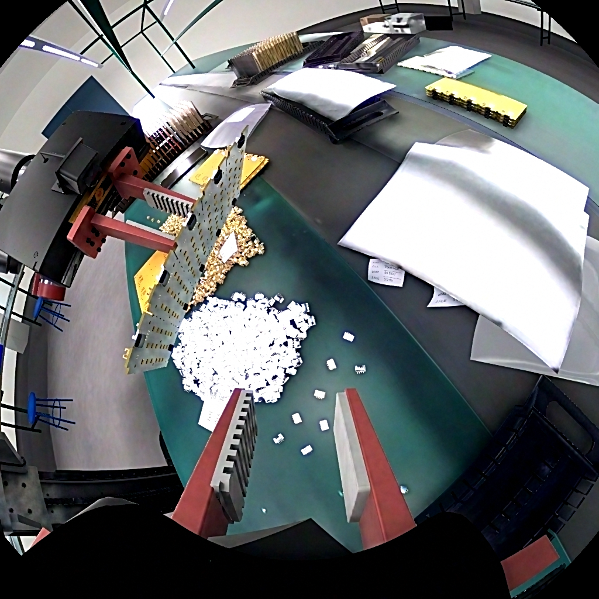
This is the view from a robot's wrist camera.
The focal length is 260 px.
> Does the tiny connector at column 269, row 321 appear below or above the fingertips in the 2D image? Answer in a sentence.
In the 2D image, the tiny connector at column 269, row 321 is above the fingertips.
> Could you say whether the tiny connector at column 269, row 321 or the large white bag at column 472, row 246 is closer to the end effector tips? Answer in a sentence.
When the tiny connector at column 269, row 321 and the large white bag at column 472, row 246 are compared by distance to the fingertips, the closer is the tiny connector.
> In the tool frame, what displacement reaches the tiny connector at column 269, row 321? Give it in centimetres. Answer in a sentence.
The hand-frame displacement from the fingertips to the tiny connector at column 269, row 321 is 3.4cm to the left, 4.3cm down and 22.1cm forward.
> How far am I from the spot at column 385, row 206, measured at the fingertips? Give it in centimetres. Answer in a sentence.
The separation between the fingertips and the spot at column 385, row 206 measures 32.1cm.
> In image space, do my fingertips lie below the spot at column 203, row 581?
No.
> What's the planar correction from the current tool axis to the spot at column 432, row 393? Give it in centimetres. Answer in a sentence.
The sideways and vertical offset from the gripper's axis to the spot at column 432, row 393 is 13.5cm to the right and 8.8cm down.
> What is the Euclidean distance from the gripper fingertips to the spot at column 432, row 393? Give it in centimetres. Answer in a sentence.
From the end effector fingertips to the spot at column 432, row 393 it is 20.2cm.
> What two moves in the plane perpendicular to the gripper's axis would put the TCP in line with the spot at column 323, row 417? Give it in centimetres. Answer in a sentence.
In the gripper's own frame, pointing the fingers straight at the spot at column 323, row 417 calls for a shift of 2.7cm to the right and 12.7cm down.
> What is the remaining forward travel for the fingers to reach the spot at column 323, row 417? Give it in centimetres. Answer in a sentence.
The gripper's remaining advance to be level with the spot at column 323, row 417 is 14.5cm.
